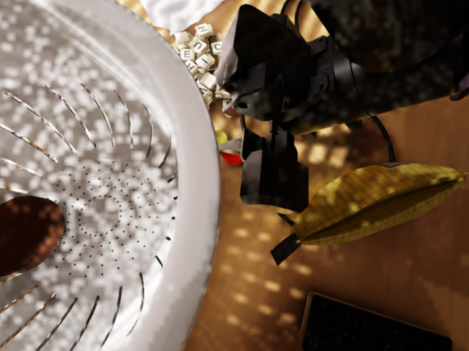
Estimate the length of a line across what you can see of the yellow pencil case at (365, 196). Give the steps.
True span ≈ 7.7 cm
Endpoints: (355, 169), (378, 231)
Span in pixels = √((378 - 355)² + (231 - 169)²) = 66 px
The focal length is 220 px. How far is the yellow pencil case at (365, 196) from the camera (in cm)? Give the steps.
Depth = focal length × true span / span in pixels = 220 × 7.7 / 66 = 25.7 cm
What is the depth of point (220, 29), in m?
0.350
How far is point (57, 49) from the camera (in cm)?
15.1
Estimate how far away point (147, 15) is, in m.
0.344
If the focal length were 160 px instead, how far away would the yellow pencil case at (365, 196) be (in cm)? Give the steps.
Depth = focal length × true span / span in pixels = 160 × 7.7 / 66 = 18.7 cm
